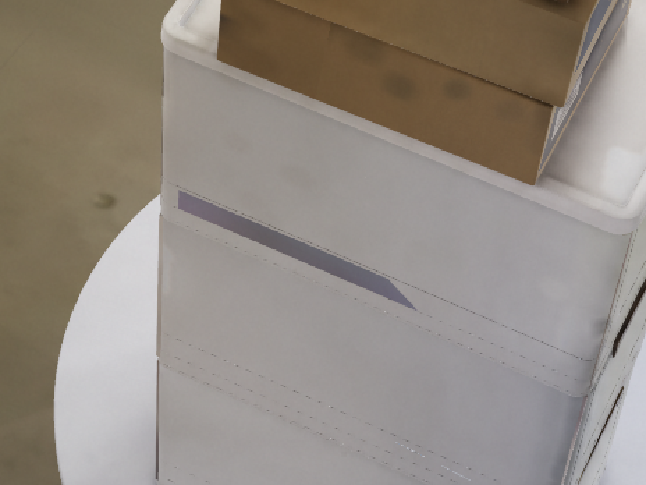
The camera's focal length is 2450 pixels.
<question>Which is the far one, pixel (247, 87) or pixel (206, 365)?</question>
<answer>Pixel (206, 365).</answer>
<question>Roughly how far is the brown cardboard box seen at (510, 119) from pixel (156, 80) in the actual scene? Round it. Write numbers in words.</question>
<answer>Two hundred sixteen centimetres.</answer>
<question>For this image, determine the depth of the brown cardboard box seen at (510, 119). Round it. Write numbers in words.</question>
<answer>Two hundred twelve centimetres.</answer>
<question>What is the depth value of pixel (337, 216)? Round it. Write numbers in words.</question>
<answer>Two hundred thirty-five centimetres.</answer>
